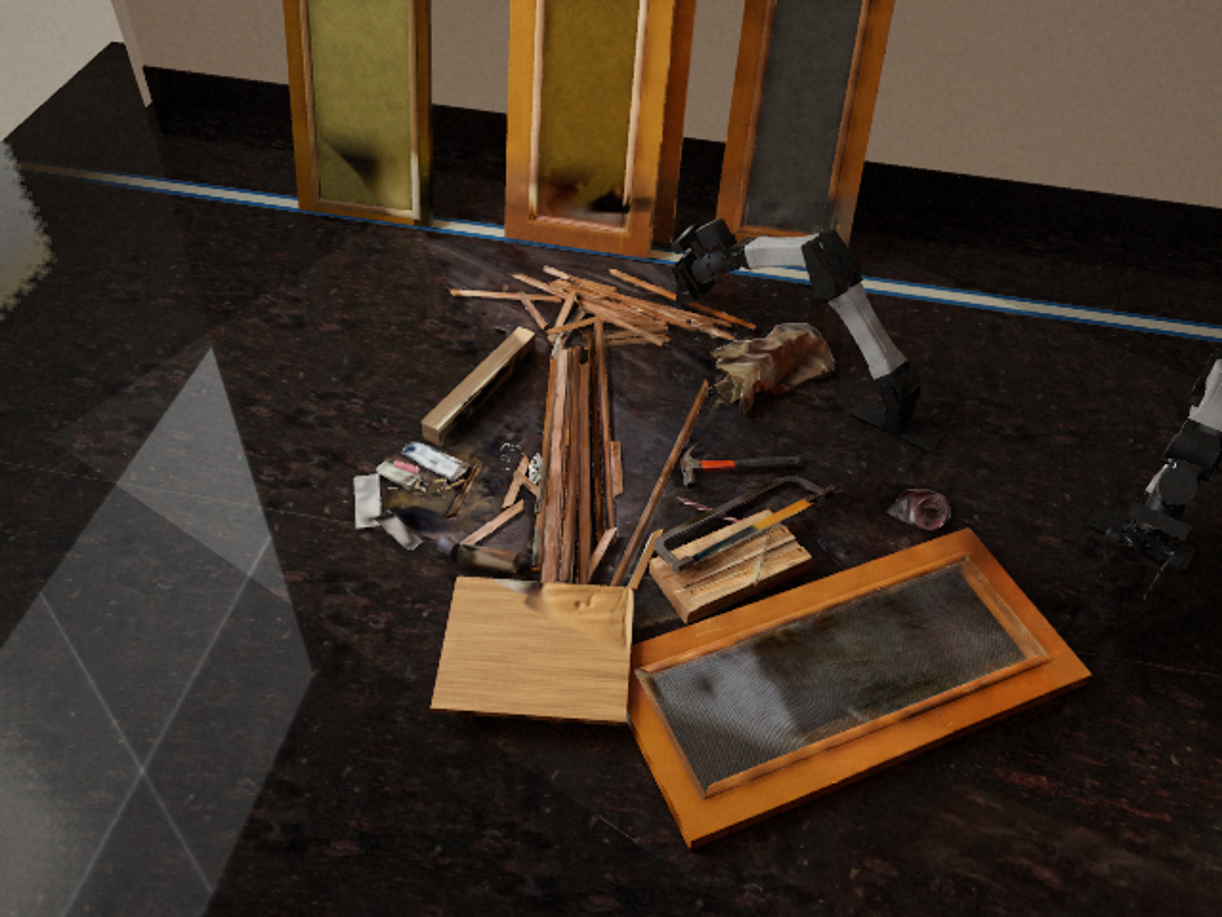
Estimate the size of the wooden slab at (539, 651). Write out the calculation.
Physical size ~ 32.9 cm
Opposite edges: (443, 645), (629, 658)
Size in pixels = sqrt((629 - 443)**2 + (658 - 645)**2) = 186 px
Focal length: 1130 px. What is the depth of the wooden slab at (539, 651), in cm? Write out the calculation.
Depth = focal length * physical size / size in pixels = 1130 * 32.9 / 186 = 199.9 cm
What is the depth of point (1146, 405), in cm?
253.8
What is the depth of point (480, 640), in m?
1.996
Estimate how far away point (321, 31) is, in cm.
271.8
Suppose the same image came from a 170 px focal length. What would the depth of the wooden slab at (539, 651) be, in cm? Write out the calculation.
Depth = focal length * physical size / size in pixels = 170 * 32.9 / 186 = 30.1 cm
